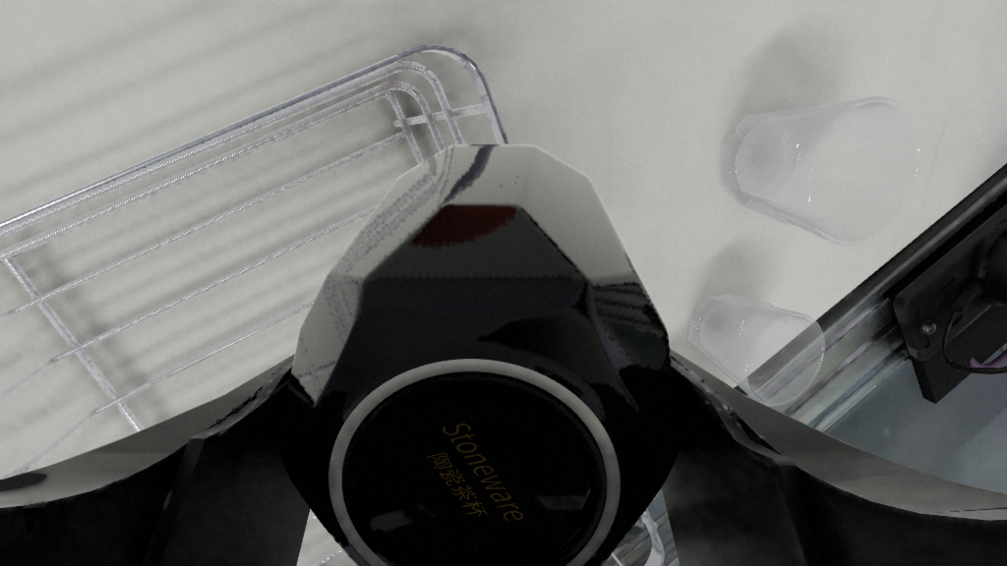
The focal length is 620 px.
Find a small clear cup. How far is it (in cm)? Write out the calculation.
Location: (778, 340)
Edges: (727, 376), (785, 309)
Span in pixels = sqrt((785 - 727)^2 + (376 - 309)^2) = 89 px
Actual span: about 5.8 cm
Depth = focal length * actual span / span in pixels = 620 * 5.8 / 89 = 40.4 cm
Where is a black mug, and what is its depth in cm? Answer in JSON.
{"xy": [465, 289], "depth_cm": 9.8}
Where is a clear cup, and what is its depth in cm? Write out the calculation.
Location: (780, 160)
Edges: (812, 107), (832, 242)
Span in pixels = sqrt((832 - 812)^2 + (242 - 107)^2) = 136 px
Actual span: about 8.0 cm
Depth = focal length * actual span / span in pixels = 620 * 8.0 / 136 = 36.5 cm
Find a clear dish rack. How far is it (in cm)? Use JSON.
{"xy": [194, 148], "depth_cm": 24.2}
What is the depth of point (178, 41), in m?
0.300
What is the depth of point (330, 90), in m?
0.254
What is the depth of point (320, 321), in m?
0.114
